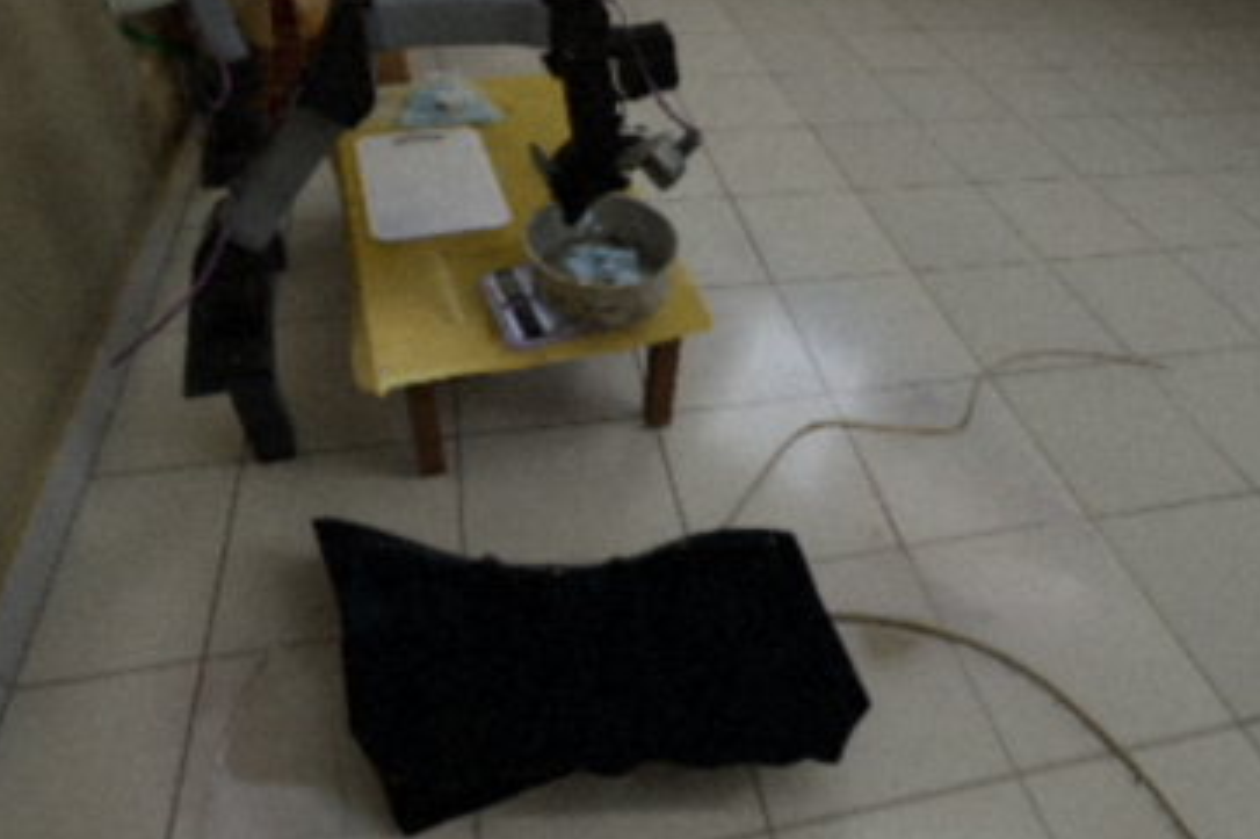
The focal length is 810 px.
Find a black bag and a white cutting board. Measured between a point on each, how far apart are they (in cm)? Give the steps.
Black bag: pixel (670, 642), depth ≈ 89.6 cm
White cutting board: pixel (419, 200), depth ≈ 125.0 cm
Offset in the image plane ≈ 67.1 cm
Depth offset = 125.0 - 89.6 = 35.4 cm
Total distance = sqrt(offset in the image plane^2 + depth offset^2) = sqrt(67.1^2 + 35.4^2) = 75.9 cm
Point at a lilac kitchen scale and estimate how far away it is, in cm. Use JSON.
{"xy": [530, 315], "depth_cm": 105.2}
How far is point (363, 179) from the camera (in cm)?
128.2
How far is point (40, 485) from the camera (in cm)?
100.8
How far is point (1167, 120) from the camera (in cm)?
224.2
